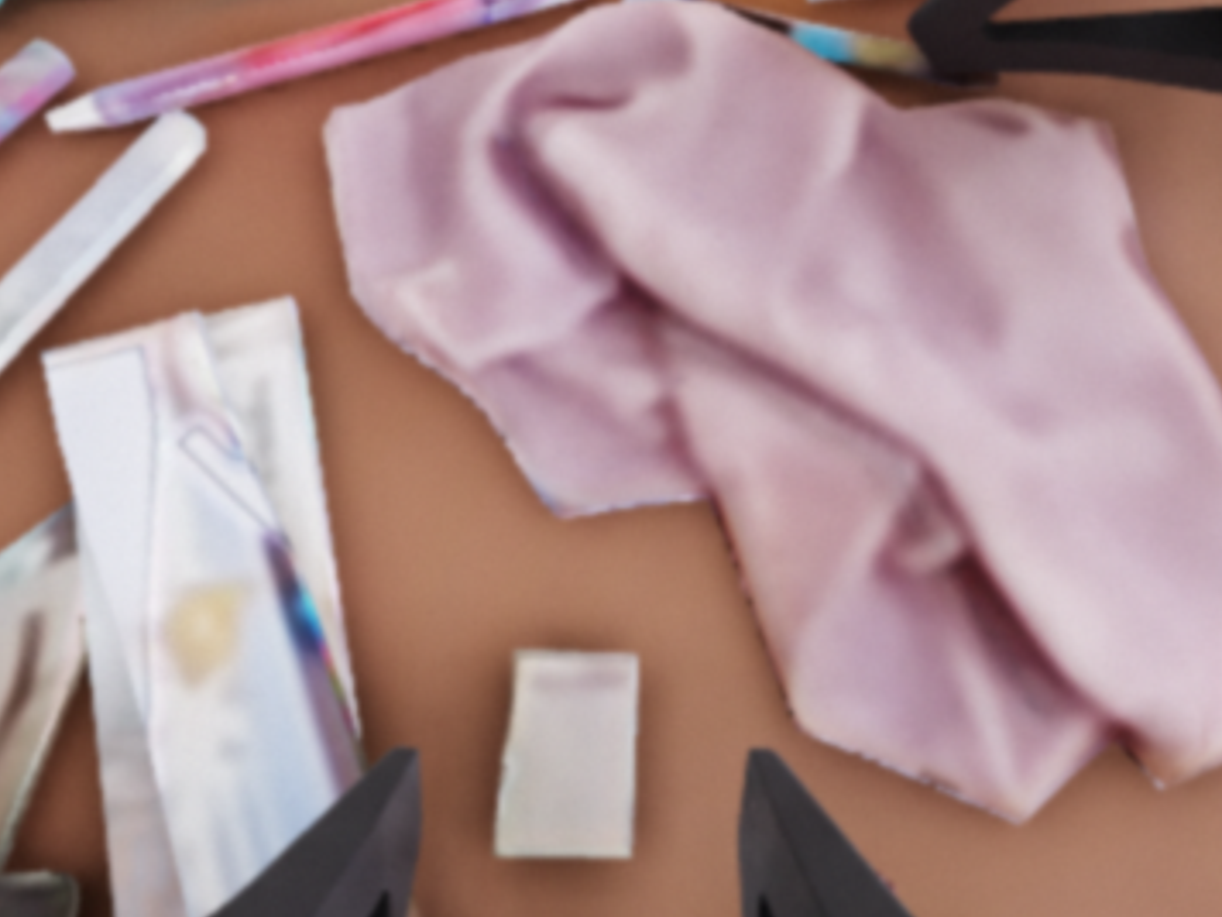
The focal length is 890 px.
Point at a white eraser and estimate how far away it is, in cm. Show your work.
Pixel: (581, 695)
Opposite edges: (505, 751), (634, 755)
Apparent span = √((634 − 505)² + (755 − 751)²) = 129 px
Actual span ≈ 2.1 cm
Depth = focal length × actual span ÷ apparent span = 890 × 2.1 ÷ 129 = 14.5 cm
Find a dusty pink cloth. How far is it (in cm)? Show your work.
Pixel: (616, 221)
Opposite edges: (634, 0), (1010, 820)
Apparent span = √((1010 − 634)² + (820 − 0)²) = 902 px
Actual span ≈ 18.3 cm
Depth = focal length × actual span ÷ apparent span = 890 × 18.3 ÷ 902 = 18.1 cm
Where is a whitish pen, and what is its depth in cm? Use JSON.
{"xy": [70, 245], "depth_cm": 18.8}
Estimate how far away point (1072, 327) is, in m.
0.18
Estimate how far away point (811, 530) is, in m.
0.16
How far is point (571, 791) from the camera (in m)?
0.14
